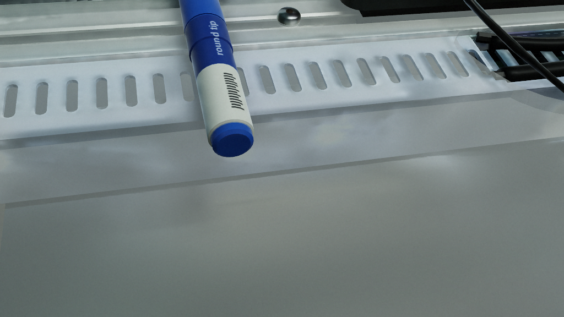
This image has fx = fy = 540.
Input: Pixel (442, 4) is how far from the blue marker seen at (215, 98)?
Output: Measured point to point, the blue marker seen at (215, 98) and pixel (442, 4) are 5.3 inches apart.
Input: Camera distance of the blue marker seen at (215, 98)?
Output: The distance from the camera to the blue marker seen at (215, 98) is 7.5 inches.
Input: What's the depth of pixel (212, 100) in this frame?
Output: From the lens, pixel (212, 100) is about 7.5 inches away.
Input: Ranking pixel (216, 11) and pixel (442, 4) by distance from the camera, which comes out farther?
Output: Given pixel (216, 11) and pixel (442, 4), the farther one from the lens is pixel (442, 4).
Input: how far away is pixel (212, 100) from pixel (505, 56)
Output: From pixel (505, 56) to pixel (212, 100) it is 5.8 inches.
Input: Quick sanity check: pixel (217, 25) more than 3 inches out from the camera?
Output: yes
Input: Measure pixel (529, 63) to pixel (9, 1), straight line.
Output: The estimated distance from pixel (9, 1) to pixel (529, 63) is 9.1 inches.
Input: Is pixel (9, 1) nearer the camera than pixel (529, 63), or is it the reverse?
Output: Out of pixel (9, 1) and pixel (529, 63), closest to the camera is pixel (529, 63).
